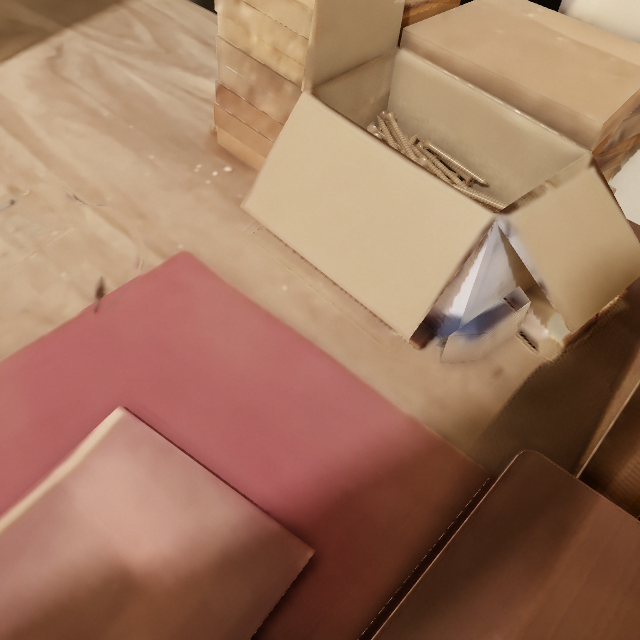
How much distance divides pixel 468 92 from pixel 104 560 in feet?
0.992

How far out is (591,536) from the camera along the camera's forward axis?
0.268 m

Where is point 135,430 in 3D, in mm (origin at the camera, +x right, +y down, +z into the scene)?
(-86, 52, 314)

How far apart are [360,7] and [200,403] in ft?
0.738

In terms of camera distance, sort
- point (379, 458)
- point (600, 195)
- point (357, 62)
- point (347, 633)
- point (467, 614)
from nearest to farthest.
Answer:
1. point (467, 614)
2. point (347, 633)
3. point (379, 458)
4. point (600, 195)
5. point (357, 62)

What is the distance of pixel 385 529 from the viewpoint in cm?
29.5

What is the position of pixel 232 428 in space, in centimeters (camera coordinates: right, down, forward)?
(-4.2, 5.2, 32.4)

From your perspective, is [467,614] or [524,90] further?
[524,90]

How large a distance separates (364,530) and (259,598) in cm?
5.4

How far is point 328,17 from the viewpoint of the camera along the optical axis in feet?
1.129

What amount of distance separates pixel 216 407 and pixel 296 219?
0.109m

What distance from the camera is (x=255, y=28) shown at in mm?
399

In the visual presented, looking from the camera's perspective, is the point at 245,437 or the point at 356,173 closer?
the point at 245,437

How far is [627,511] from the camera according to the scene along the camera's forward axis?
0.956ft

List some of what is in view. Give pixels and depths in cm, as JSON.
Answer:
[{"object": "wood block", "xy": [261, 142], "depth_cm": 44.6}, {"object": "open cardboard box", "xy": [393, 251], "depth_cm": 33.0}]

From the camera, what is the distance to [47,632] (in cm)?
25.5

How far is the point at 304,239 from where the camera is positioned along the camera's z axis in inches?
14.03

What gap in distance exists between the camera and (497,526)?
0.880 ft
